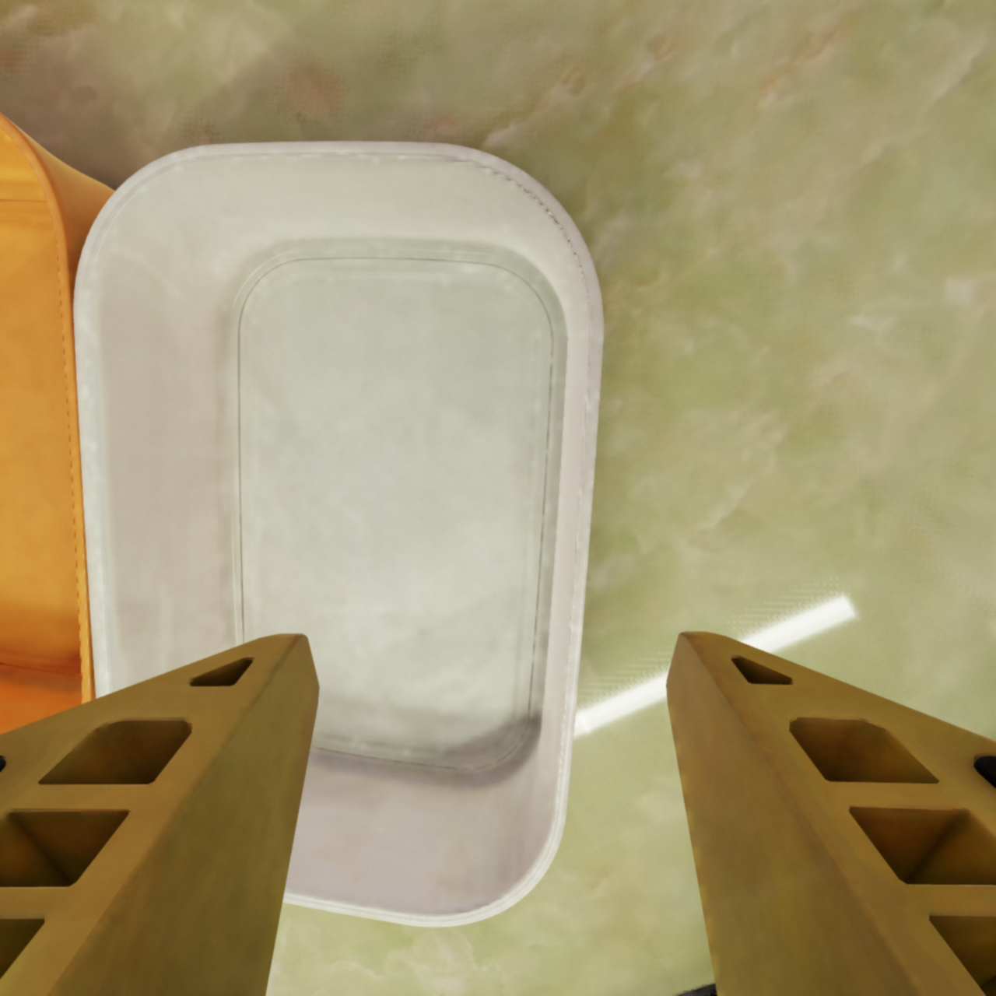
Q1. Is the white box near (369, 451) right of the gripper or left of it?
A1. Left

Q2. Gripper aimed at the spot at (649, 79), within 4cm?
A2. Nope

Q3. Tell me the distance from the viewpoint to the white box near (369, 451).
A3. 26.0cm

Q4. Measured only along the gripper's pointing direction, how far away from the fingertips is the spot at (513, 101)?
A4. 21.3cm

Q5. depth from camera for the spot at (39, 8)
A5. 25.9cm

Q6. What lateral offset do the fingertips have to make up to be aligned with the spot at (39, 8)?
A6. Left 18.2cm

